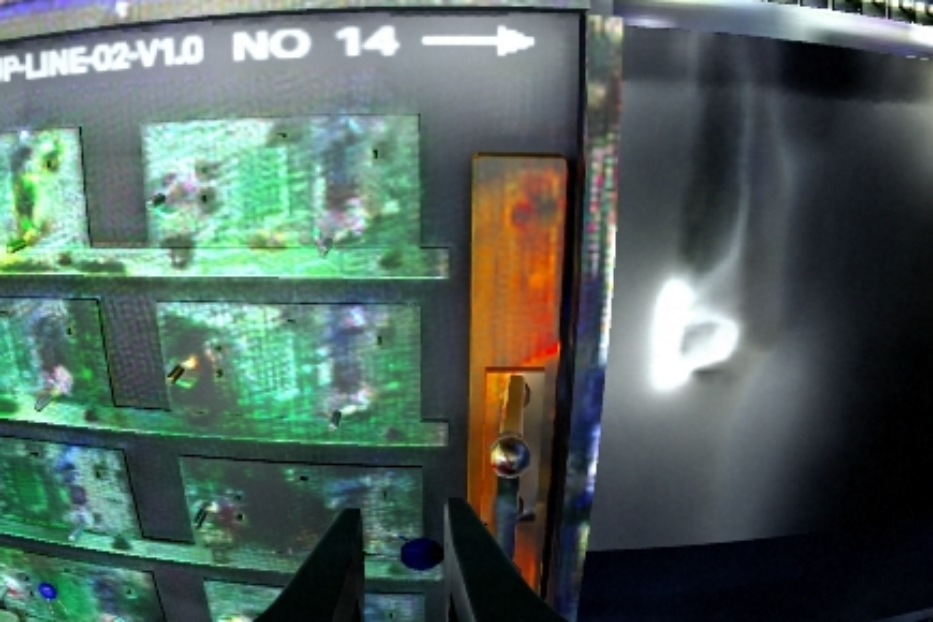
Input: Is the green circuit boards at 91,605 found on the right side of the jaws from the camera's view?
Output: no
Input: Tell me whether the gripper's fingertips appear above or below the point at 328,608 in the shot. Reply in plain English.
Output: In the shot, the gripper's fingertips are above the point at 328,608.
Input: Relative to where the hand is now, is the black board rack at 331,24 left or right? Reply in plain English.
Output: The black board rack at 331,24 is positioned to the gripper's left.
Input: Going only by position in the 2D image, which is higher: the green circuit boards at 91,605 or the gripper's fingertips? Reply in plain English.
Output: The gripper's fingertips are higher in the 2D image.
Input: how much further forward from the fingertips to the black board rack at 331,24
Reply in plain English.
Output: The forward offset of the black board rack at 331,24 from the gripper's fingertips along the approach axis is 78 mm.
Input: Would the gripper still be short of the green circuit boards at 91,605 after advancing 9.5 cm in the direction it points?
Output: no
